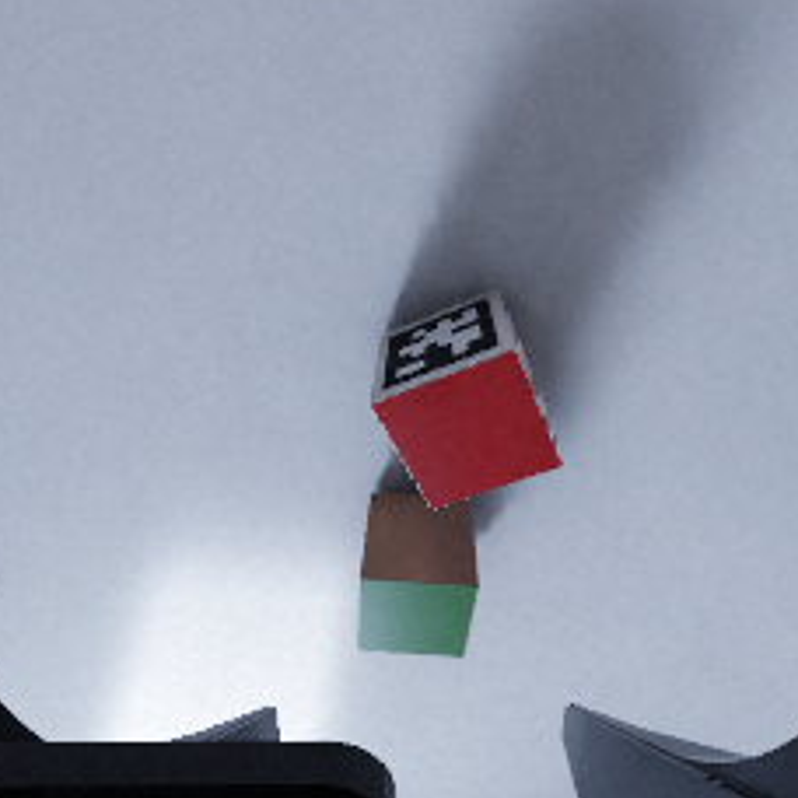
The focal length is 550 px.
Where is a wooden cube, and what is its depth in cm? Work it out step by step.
Location: (404, 614)
Edge pixels: (361, 571), (479, 578)
Span in pixels = √((479 - 361)² + (578 - 571)²) = 118 px
Actual span ≈ 3.8 cm
Depth = focal length · actual span / span in pixels = 550 · 3.8 / 118 = 17.7 cm
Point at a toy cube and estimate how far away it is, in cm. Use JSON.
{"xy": [484, 442], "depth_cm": 14.8}
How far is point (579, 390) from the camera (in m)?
0.188
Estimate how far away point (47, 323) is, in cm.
17.6
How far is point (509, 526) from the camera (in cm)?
22.2
